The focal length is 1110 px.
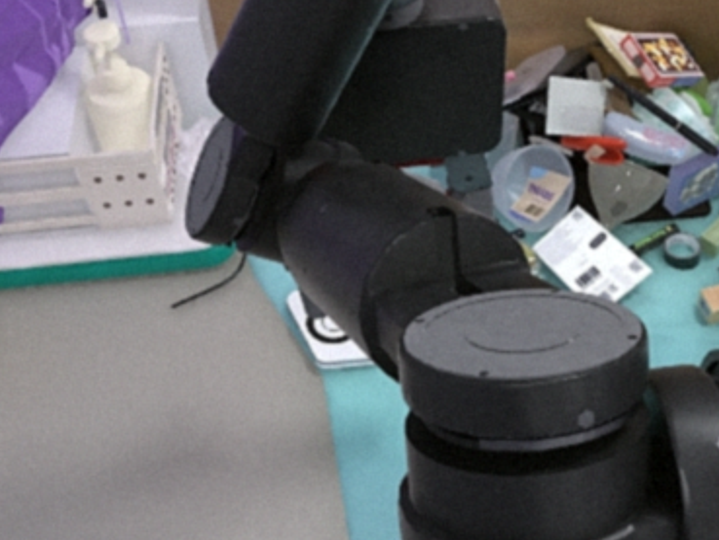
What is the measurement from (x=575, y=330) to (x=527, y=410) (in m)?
0.048

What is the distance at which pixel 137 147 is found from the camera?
1.144 metres

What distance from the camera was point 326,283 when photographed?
1.678 ft

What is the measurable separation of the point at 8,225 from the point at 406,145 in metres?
0.536

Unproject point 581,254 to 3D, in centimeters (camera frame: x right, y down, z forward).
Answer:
(21.9, -1.5, 108.5)

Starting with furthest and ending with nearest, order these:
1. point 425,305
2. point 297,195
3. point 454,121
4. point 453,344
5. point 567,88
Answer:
point 567,88 → point 454,121 → point 297,195 → point 425,305 → point 453,344

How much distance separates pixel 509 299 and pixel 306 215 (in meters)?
0.142

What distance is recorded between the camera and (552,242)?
1.101 meters

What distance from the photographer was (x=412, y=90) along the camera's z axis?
688mm

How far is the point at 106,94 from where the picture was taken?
1115mm

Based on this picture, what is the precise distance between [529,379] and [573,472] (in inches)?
1.50

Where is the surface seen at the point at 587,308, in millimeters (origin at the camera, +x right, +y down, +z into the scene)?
(89, 15, 428)

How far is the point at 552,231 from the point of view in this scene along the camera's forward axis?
1108 millimetres

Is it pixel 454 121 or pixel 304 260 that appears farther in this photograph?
pixel 454 121

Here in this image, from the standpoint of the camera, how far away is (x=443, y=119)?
2.328 feet

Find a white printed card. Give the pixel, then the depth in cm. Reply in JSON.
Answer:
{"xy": [579, 264], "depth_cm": 107.9}

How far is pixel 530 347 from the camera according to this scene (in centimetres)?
39.5

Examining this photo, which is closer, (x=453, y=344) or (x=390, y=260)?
(x=453, y=344)
